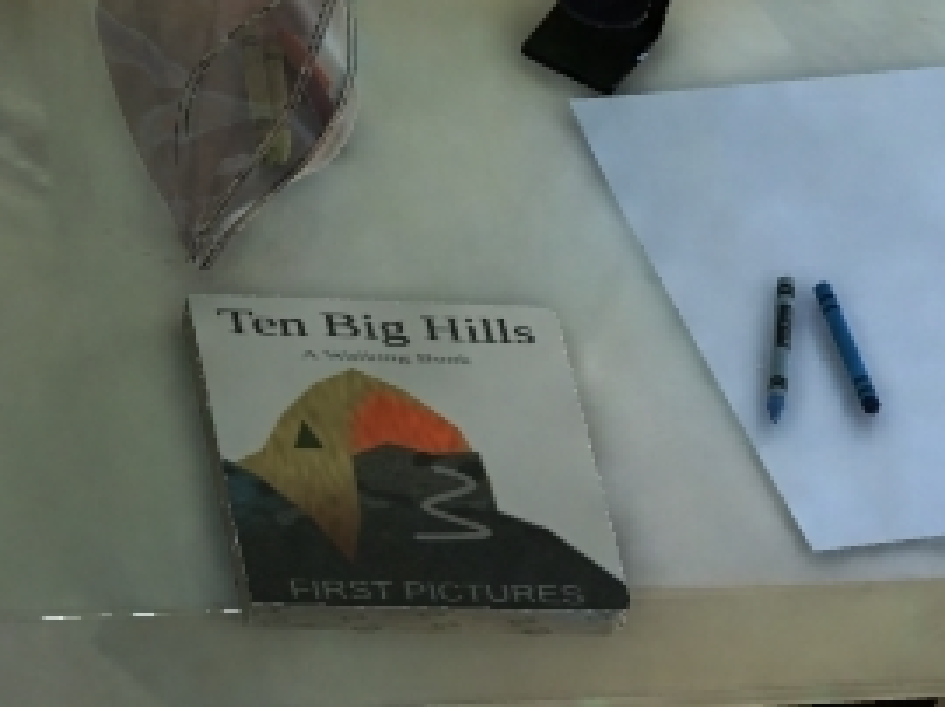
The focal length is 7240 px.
| estimated 3D distance, the book at x=323, y=526 to the translucent plastic bag at x=267, y=78 | 0.2 m |
